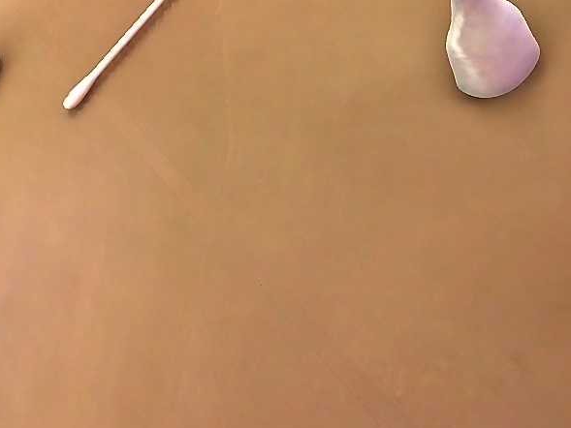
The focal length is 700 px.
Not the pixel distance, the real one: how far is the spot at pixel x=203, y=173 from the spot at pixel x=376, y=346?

Approximately 5.9cm

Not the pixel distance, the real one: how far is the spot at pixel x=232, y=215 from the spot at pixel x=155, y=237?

Approximately 1.9cm

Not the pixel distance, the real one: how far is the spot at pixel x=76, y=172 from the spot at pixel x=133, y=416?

Approximately 7.4cm

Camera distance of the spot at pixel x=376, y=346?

Approximately 12.0cm

